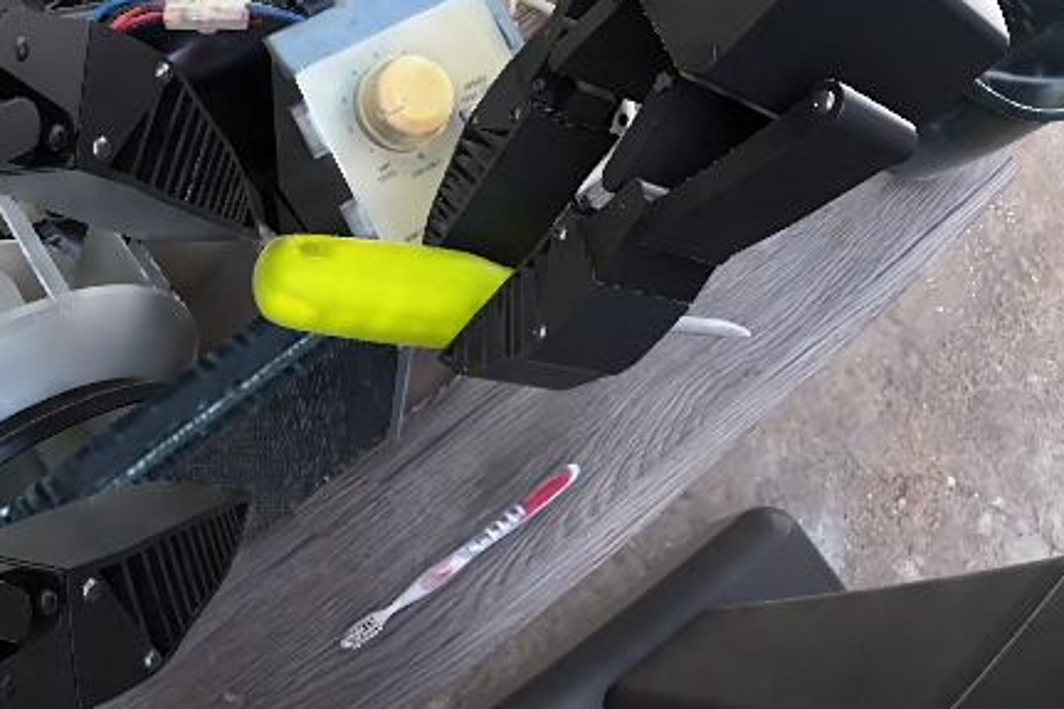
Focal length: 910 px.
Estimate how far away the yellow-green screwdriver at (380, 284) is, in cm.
22.1
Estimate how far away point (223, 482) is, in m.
0.327
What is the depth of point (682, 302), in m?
0.199
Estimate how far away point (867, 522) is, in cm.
130.0
